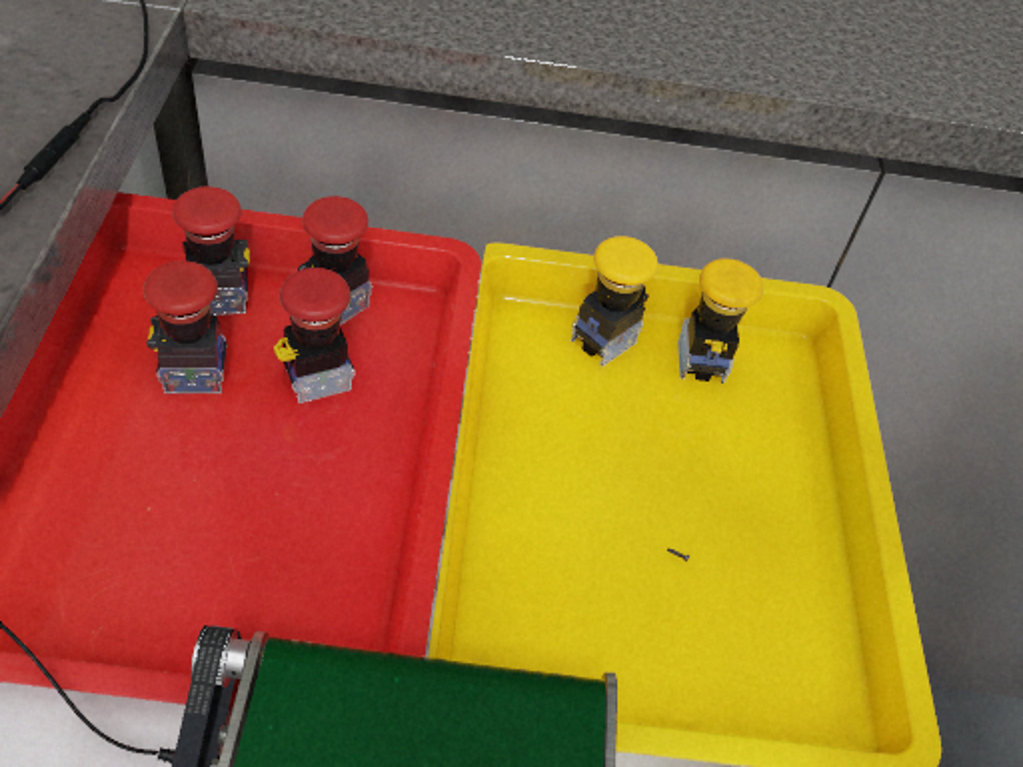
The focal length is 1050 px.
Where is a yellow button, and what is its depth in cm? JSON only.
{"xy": [734, 292], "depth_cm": 59.4}
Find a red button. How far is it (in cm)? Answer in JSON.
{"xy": [324, 362], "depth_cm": 58.4}
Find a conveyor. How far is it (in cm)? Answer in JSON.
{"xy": [192, 736], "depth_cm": 41.7}
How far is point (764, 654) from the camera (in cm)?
53.3
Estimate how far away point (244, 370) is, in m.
0.612
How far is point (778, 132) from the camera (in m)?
0.710
